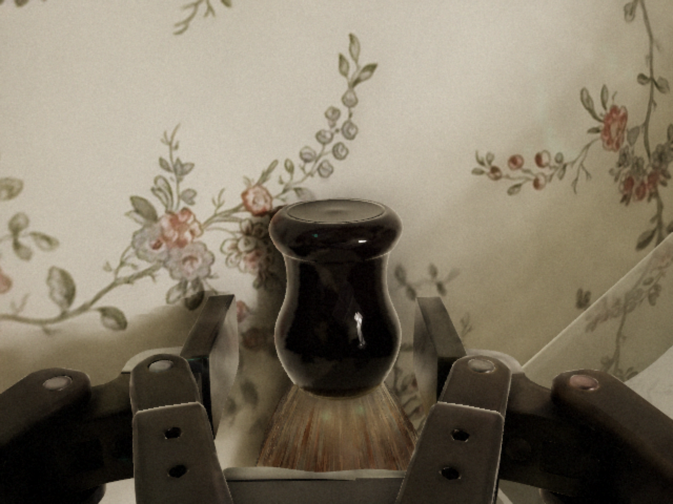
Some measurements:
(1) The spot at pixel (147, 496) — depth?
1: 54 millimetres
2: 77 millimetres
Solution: 2
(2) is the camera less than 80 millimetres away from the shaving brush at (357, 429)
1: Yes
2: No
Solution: 2
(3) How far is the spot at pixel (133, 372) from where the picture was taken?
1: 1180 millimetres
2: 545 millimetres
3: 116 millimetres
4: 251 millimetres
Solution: 3
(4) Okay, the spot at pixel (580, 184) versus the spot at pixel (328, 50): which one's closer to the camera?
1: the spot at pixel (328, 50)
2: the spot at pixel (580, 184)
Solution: 1
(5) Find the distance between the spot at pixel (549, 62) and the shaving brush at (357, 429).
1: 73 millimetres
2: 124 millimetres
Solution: 2
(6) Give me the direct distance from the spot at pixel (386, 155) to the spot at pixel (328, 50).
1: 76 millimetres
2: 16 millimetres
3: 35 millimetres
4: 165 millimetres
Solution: 3
